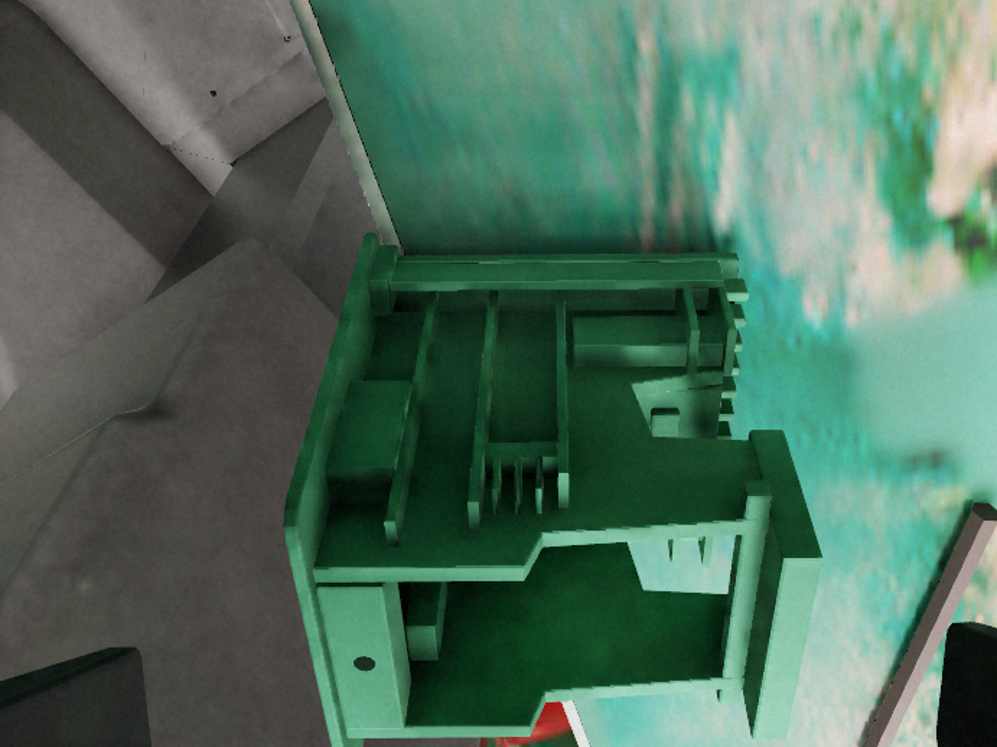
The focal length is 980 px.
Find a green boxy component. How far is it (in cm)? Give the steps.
Location: (427, 532)
Opposite edges: (288, 490), (799, 482)
Apparent span = √((799 − 288)² + (490 − 482)²) = 511 px
Real span ≈ 5.8 cm
Depth = focal length × real span ÷ apparent span = 980 × 5.8 ÷ 511 = 11.1 cm
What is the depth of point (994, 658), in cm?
8.7
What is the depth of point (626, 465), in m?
0.12
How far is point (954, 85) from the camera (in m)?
0.14
